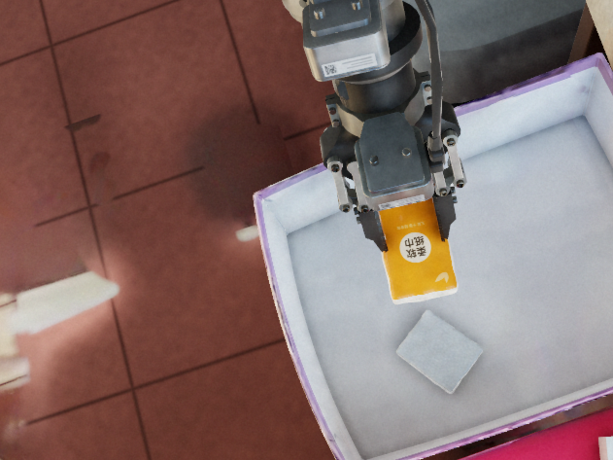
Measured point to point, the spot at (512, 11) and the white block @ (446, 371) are fifty-three centimetres apart.
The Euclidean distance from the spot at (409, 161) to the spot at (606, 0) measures thirty centimetres.
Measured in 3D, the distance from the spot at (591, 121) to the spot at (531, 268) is fifteen centimetres.
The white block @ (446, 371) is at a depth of seventy-five centimetres.
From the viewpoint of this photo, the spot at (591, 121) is eighty centimetres away.
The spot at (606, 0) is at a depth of seventy-one centimetres.
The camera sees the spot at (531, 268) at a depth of seventy-eight centimetres.
